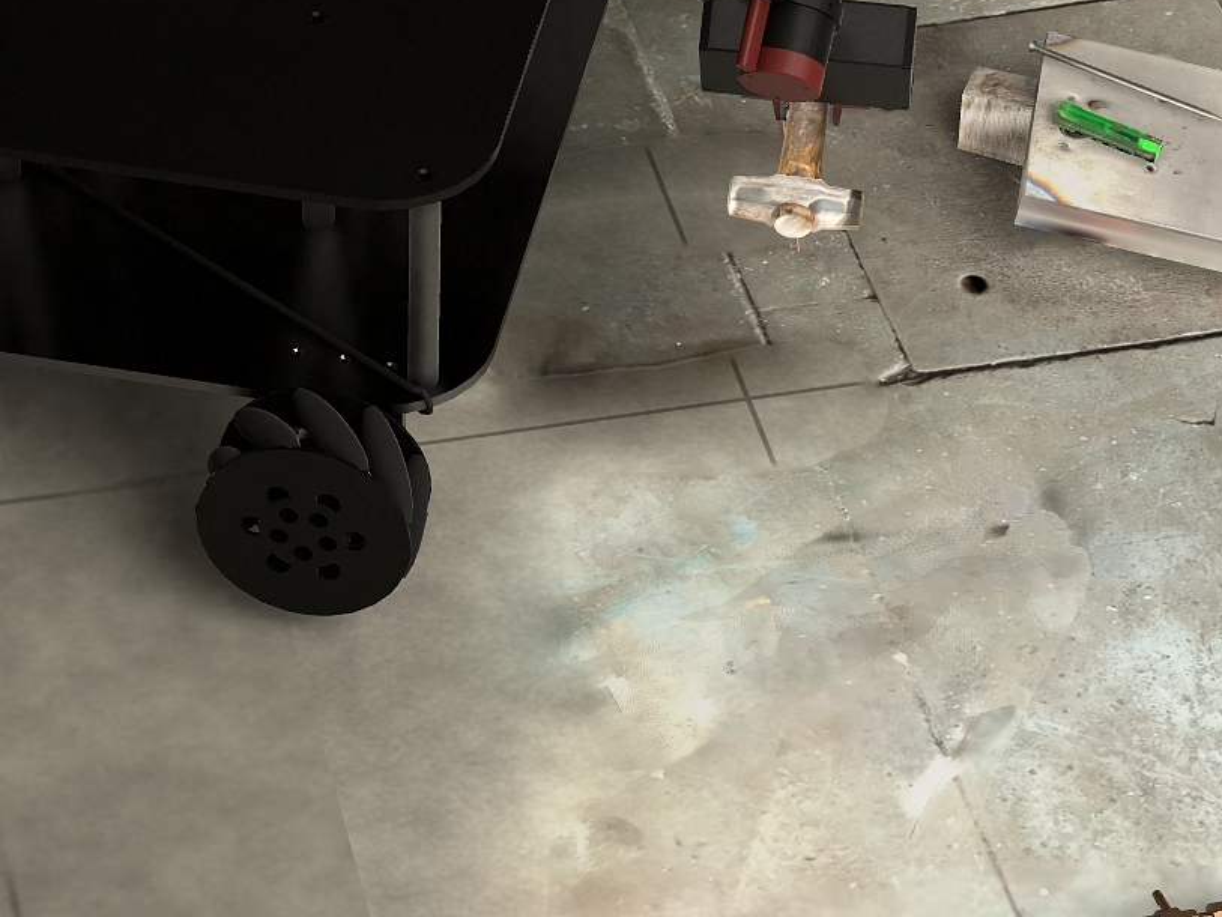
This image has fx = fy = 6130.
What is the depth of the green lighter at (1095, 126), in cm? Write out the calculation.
True size: about 8.2 cm
Edges: (1055, 111), (1160, 152)
Size in pixels = sqrt((1160 - 1055)^2 + (152 - 111)^2) = 113 px
Distance from the camera = focal length * true size / size in pixels = 6130 * 8.2 / 113 = 444.8 cm
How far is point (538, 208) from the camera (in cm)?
419.9
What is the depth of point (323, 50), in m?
4.036
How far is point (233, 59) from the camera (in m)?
4.022
